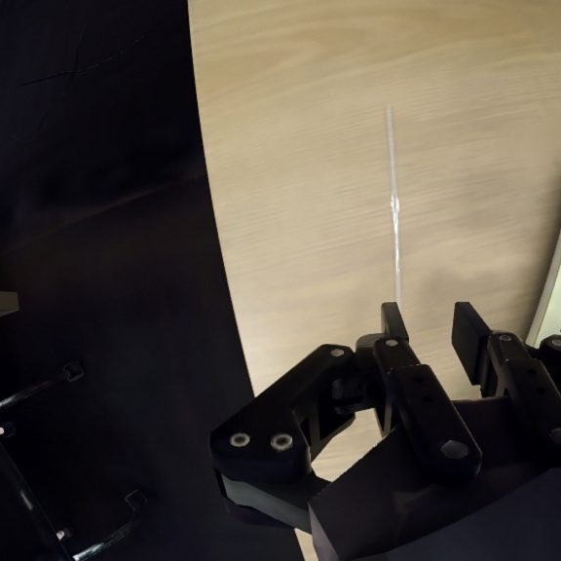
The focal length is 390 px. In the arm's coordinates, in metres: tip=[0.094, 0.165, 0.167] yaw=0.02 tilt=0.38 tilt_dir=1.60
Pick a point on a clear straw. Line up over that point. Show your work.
Clear straw: pixel (396, 230)
Where the gripper would land: (400, 314)
Offset right in the image ≈ -0.001 m
Offset up in the image ≈ 0.058 m
Image right, in the arm's axes = (cos(yaw), sin(yaw)) = (cos(0.02), sin(0.02)) = (1.000, 0.020)
Image up, in the arm's axes = (-sin(yaw), cos(yaw)) = (-0.020, 1.000)
Move = offset right × image right + offset up × image up = -0.001 × (1.000, 0.020) + 0.058 × (-0.020, 1.000) = (-0.002, 0.058) m
Goal = tip + move = (0.094, 0.165) + (-0.002, 0.058) = (0.092, 0.223) m
Distance to move = √((-0.002)² + 0.058²) = 0.058 m
Lined up before the move (within 0.02 m)? 0.058 ≥ 0.02, so no
